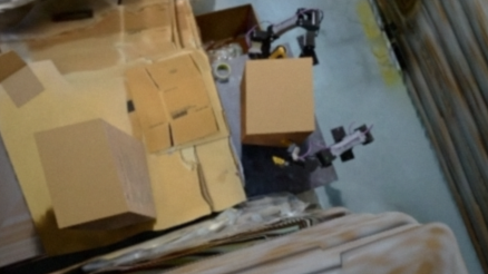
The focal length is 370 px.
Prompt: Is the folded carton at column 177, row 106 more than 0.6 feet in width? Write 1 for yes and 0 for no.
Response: 1

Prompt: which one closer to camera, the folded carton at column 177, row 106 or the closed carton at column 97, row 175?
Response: Pretty sure it's the closed carton.

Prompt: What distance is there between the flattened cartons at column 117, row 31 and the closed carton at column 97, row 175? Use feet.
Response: ~3 feet

